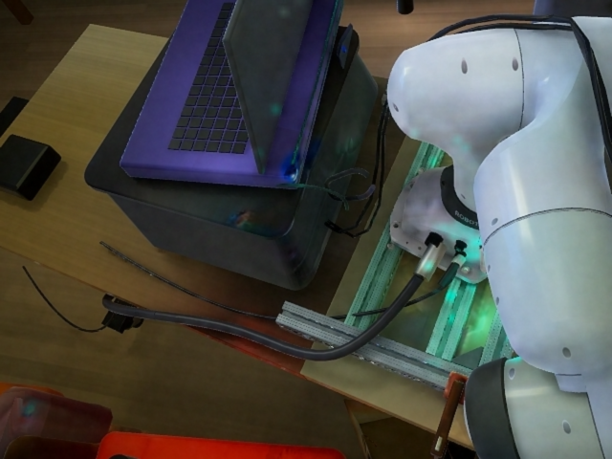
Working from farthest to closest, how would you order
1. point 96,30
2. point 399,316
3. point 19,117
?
point 96,30 → point 19,117 → point 399,316

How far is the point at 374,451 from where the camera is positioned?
1.513 m

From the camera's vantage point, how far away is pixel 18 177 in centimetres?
110.2

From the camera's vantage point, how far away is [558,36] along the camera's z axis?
0.510 m

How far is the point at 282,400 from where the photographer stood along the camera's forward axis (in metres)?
1.639

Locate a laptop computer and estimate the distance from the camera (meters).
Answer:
(248, 87), 0.593 meters

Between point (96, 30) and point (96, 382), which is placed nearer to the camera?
point (96, 30)

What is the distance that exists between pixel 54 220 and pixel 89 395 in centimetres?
90.5

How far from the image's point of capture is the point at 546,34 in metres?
0.515

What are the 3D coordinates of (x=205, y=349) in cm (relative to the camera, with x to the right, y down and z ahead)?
(-33.0, 39.3, 177.4)

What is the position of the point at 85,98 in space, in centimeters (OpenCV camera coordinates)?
(-51.4, -30.4, 126.3)

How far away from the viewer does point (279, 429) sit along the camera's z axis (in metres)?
1.598

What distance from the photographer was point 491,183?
470mm

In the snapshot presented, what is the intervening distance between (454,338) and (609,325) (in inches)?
16.08

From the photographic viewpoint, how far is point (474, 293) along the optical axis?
2.728 ft

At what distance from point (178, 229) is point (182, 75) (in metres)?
0.243

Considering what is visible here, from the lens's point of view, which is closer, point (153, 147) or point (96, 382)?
point (153, 147)

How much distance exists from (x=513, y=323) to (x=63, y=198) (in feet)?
3.226
